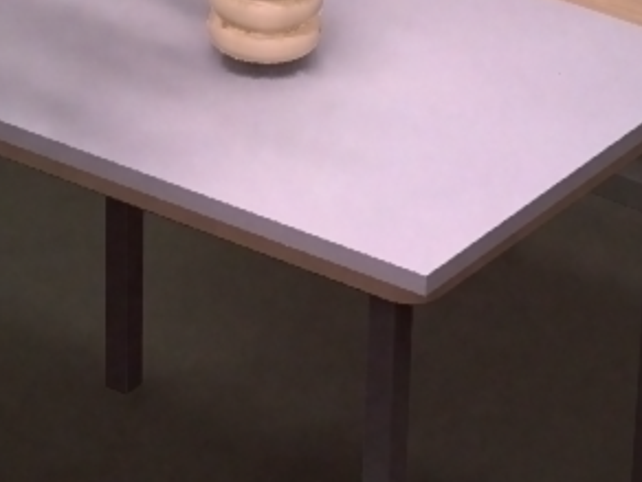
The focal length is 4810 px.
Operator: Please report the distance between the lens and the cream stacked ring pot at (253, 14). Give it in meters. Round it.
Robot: Roughly 4.3 m.
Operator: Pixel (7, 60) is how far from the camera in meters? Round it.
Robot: Roughly 4.4 m.
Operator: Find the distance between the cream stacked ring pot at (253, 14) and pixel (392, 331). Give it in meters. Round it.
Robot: Roughly 0.3 m.
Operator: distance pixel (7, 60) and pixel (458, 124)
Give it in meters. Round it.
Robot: Roughly 0.4 m.
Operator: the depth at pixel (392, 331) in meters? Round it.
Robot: Roughly 4.2 m.
